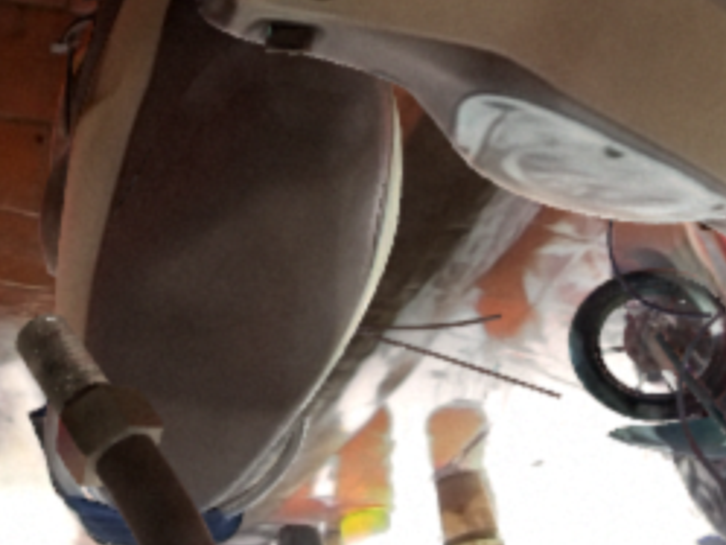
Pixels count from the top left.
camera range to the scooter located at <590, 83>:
288 mm
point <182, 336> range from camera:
929 mm
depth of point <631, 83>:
286 mm
